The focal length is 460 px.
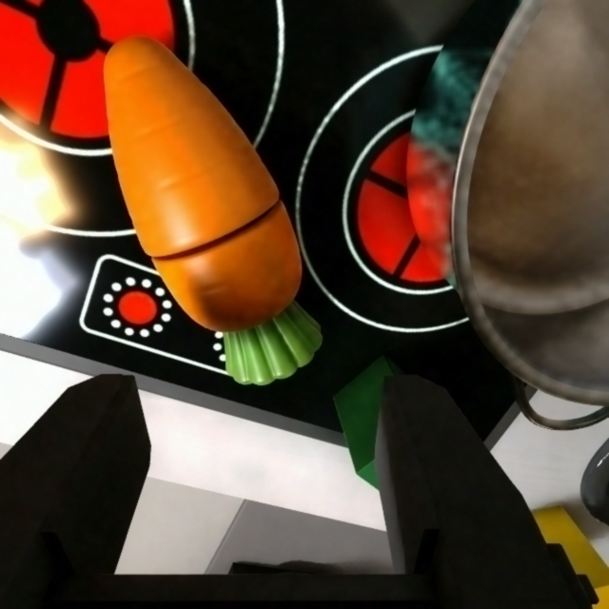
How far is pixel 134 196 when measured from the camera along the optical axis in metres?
0.102

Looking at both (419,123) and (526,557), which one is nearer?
(526,557)

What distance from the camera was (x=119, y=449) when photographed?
3.27 inches

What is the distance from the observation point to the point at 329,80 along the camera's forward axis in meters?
0.126

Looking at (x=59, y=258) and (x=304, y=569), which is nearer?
(x=59, y=258)

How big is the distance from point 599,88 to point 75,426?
0.163 meters

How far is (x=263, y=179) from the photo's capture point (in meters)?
0.109

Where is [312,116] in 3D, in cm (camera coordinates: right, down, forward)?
(0.2, -5.3, 13.0)

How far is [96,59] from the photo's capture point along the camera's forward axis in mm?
117

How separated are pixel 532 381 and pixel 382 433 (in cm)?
4.8

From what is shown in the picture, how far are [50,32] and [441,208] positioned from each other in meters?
0.106

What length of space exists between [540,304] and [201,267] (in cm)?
12.2

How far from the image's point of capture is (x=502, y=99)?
133mm

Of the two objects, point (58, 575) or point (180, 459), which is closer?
point (58, 575)

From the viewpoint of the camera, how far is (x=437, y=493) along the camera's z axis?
0.067m

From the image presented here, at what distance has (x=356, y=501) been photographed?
0.205 meters

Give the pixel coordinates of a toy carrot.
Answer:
[183,190]

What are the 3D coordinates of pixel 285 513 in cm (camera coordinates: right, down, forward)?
(-1.5, 16.8, 36.7)
